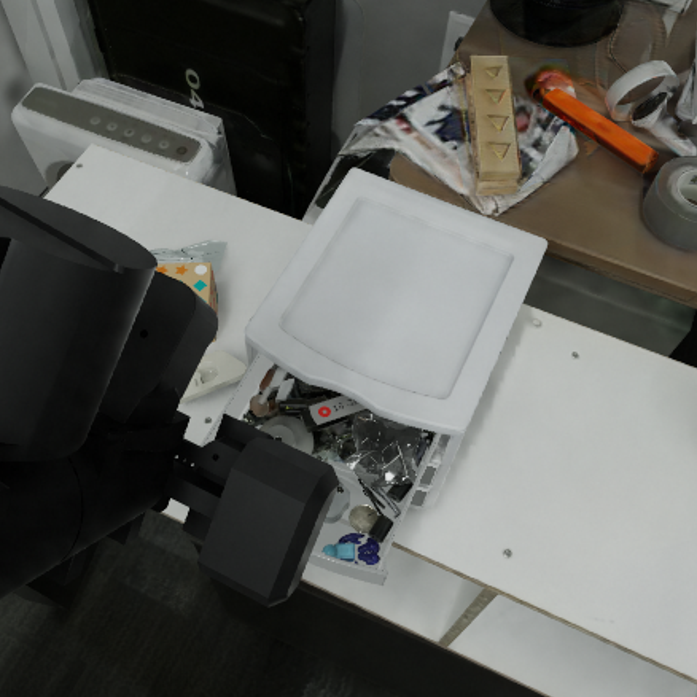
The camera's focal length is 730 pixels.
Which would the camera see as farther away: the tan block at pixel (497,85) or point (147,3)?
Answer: Point (147,3)
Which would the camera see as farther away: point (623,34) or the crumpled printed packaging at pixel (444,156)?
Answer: Point (623,34)
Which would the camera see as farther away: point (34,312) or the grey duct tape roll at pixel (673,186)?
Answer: The grey duct tape roll at pixel (673,186)
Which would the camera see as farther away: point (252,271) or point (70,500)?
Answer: Point (252,271)
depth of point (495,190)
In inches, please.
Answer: Approximately 37.4 in
